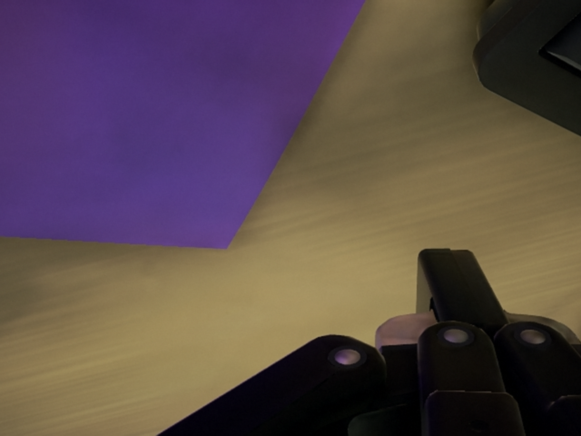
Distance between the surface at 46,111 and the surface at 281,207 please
Roughly 78 mm
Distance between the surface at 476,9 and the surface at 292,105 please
Roughly 46 mm
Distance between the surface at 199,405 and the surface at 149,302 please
Roughly 98 mm
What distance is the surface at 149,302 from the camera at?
Roughly 254 mm
